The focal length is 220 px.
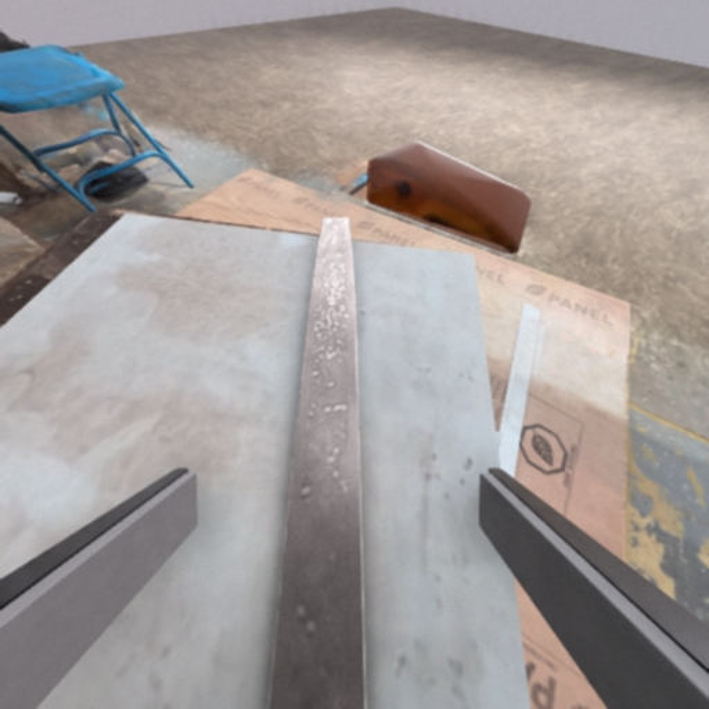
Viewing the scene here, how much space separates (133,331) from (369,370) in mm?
133

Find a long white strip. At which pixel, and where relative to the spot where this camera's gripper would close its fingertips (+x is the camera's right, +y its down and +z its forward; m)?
(517, 385), offset (0.472, 0.044, 0.554)

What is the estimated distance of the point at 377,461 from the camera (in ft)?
0.31

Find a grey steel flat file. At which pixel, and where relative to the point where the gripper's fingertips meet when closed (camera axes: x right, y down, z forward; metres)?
(323, 463), offset (-0.007, -0.002, 0.019)

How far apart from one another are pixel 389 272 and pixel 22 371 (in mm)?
205

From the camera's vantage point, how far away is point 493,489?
62mm

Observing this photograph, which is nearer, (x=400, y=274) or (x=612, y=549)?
(x=400, y=274)

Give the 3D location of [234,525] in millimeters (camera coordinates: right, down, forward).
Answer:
(-46, 65, 83)

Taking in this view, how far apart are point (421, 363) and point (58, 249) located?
29.4cm

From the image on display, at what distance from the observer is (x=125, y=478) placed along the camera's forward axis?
0.294 ft

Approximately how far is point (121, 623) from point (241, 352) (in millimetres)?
101

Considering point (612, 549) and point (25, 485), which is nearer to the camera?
point (25, 485)

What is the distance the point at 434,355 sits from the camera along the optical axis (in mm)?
117

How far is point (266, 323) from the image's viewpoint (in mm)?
125

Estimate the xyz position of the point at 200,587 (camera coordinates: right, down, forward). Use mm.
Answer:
(-53, 81, 75)

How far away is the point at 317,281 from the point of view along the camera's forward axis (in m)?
0.13

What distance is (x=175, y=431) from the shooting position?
0.10 m

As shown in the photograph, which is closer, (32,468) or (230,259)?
(32,468)

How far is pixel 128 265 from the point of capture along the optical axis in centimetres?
14.5
